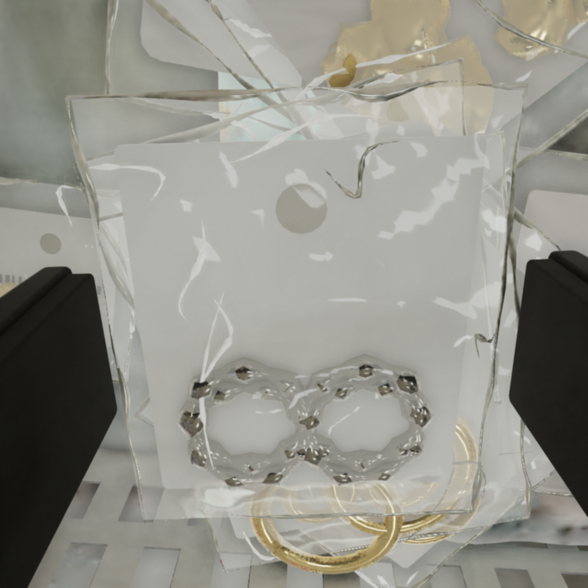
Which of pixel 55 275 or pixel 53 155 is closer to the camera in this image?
pixel 55 275

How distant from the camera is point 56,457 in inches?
2.41

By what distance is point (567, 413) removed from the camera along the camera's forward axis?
2.52 inches

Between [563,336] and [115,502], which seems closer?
[563,336]

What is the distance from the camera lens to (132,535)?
0.107 metres

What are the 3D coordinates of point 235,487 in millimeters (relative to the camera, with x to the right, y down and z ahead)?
(-10, 32, 90)

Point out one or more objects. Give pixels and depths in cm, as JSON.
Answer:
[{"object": "silver hoop earring card", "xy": [224, 217], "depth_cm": 7.3}]

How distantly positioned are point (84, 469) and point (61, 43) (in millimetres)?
76

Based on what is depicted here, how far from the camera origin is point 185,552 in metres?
0.105

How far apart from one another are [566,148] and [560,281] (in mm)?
32

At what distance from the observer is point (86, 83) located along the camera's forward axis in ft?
0.336

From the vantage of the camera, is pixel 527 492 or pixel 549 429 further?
pixel 527 492

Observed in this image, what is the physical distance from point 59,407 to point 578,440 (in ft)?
0.193

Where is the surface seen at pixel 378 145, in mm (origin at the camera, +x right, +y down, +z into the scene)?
(11, -19, 70)

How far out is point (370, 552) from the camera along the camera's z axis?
9.9 cm

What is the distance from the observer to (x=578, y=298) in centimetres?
6.1

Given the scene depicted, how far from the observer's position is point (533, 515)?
0.107 m

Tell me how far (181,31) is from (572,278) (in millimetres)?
60
